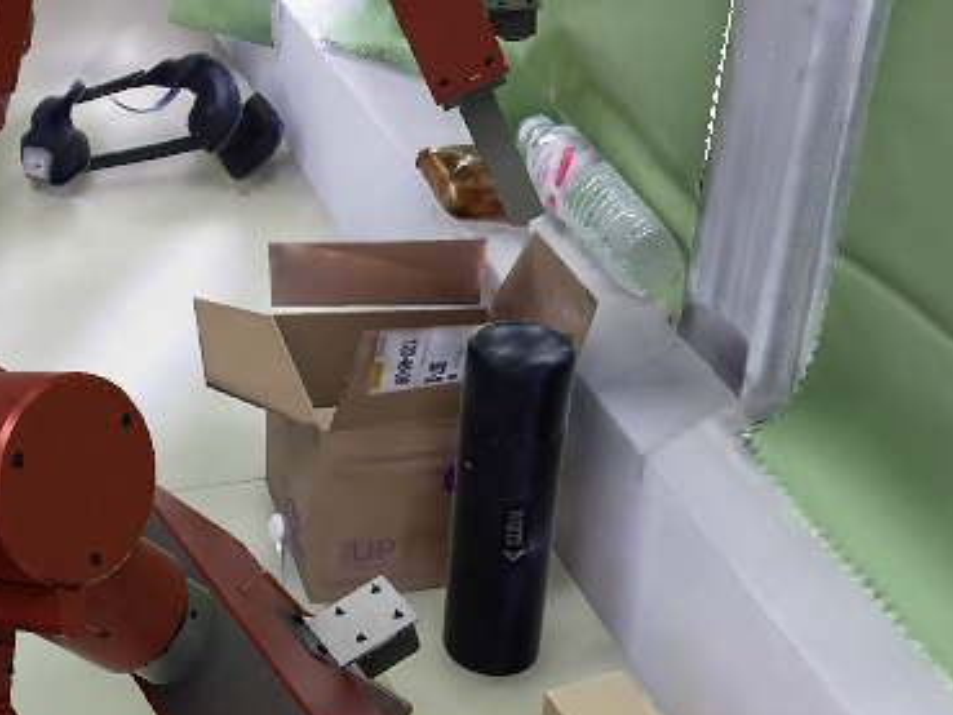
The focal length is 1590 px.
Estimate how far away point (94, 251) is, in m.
1.44
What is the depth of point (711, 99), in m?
0.95
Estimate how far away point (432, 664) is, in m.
0.98
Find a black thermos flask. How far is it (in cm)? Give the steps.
Pixel: (497, 587)
Opposite edges: (449, 544), (550, 555)
Span in pixels = √((550 - 449)² + (555 - 544)²) = 102 px
True span ≈ 5.9 cm
Distance = focal length · true span / span in pixels = 1590 · 5.9 / 102 = 92.0 cm
